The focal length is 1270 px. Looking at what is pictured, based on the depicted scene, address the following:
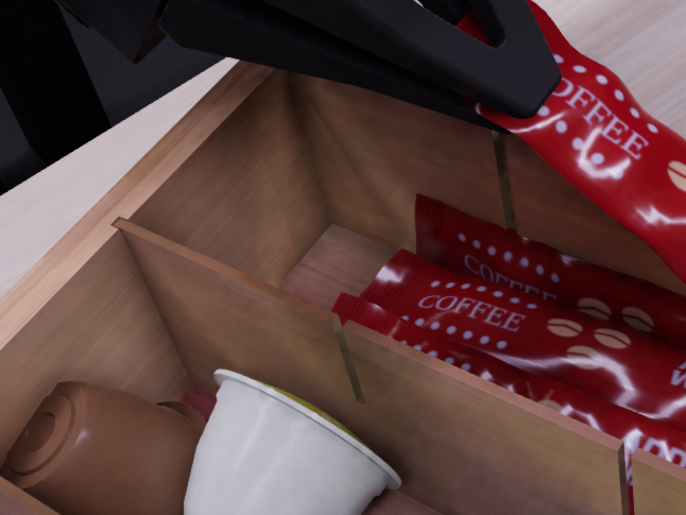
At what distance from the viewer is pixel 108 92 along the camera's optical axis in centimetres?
107.4

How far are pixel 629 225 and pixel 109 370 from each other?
0.468 feet

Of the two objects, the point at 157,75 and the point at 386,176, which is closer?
the point at 386,176

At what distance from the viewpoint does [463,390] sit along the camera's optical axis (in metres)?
0.27

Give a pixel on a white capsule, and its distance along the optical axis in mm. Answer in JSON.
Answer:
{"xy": [271, 491], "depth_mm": 292}

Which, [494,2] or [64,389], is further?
[64,389]

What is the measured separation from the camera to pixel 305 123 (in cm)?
36.5

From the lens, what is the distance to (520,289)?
342mm

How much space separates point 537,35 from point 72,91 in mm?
724

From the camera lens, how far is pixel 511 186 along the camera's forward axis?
0.33 meters

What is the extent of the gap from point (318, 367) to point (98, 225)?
67 millimetres

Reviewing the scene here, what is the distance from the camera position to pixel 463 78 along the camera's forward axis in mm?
257

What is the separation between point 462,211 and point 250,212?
6.0 cm

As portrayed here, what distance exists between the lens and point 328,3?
0.803ft

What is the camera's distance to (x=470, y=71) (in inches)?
10.12

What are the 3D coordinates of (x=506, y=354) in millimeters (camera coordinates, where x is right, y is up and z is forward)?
(41, -24, 321)

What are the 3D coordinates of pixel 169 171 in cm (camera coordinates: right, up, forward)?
(-4.5, 2.2, 32.7)

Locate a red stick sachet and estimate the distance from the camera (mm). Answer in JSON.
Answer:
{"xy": [636, 159], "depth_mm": 265}

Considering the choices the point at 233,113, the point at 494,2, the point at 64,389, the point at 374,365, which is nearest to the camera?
the point at 494,2
